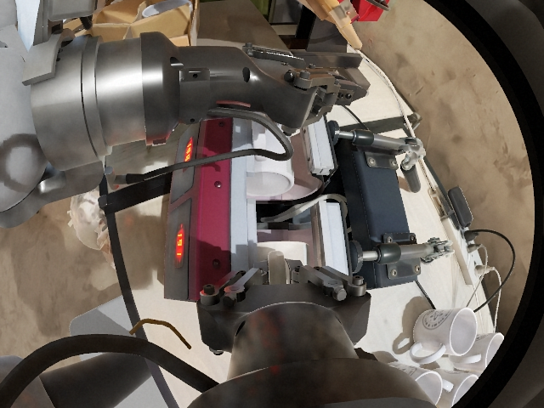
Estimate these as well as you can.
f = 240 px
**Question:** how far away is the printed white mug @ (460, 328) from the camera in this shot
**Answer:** ~0.305 metres

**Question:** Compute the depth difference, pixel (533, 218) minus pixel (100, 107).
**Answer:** ~0.252 metres

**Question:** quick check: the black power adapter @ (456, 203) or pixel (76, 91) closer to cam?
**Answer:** pixel (76, 91)

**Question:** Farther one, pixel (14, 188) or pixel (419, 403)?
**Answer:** pixel (14, 188)

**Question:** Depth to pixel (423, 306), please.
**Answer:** ~0.372 metres

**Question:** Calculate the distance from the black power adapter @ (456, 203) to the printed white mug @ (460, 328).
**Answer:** ~0.258 metres

